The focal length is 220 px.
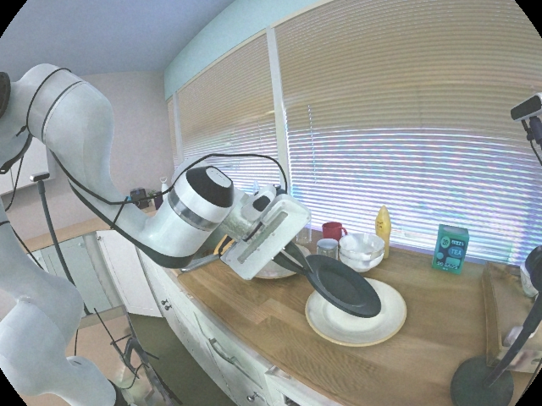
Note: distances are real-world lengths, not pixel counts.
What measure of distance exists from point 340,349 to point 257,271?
0.25m

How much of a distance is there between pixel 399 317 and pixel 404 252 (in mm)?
381

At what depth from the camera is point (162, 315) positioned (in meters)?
1.65

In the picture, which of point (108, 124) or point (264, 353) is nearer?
point (108, 124)

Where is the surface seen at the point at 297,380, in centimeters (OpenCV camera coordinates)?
(5.3, 35.4, 33.4)

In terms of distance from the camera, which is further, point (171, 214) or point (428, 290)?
point (428, 290)

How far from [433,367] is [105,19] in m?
2.21

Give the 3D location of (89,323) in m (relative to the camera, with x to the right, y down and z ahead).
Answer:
(-0.753, 0.500, 0.584)

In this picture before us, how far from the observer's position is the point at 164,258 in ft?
0.99

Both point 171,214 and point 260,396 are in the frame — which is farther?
point 260,396

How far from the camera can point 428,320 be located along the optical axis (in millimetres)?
381

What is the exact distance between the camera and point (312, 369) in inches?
13.35

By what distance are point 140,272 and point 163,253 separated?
161.7cm

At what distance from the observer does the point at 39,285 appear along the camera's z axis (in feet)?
0.58

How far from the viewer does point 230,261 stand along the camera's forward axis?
0.43 metres

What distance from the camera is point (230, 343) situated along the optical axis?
0.48 m

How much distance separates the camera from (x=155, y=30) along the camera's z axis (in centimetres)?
118.9
